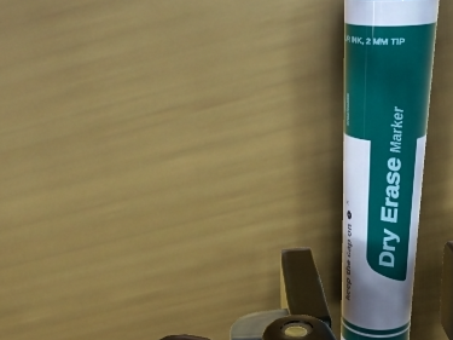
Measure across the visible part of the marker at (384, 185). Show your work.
Actual span ≈ 1.7 cm
Endpoints: (343, 185), (421, 186)
Span in pixels = √((421 - 343)² + (186 - 185)²) = 78 px
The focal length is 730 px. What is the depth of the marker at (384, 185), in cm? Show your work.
Distance from the camera = focal length · actual span / span in pixels = 730 · 1.7 / 78 = 15.9 cm
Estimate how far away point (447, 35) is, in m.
0.165
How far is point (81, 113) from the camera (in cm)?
17.2
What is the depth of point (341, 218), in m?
0.180
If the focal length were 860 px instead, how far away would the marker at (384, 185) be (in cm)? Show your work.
Distance from the camera = focal length · actual span / span in pixels = 860 · 1.7 / 78 = 18.7 cm
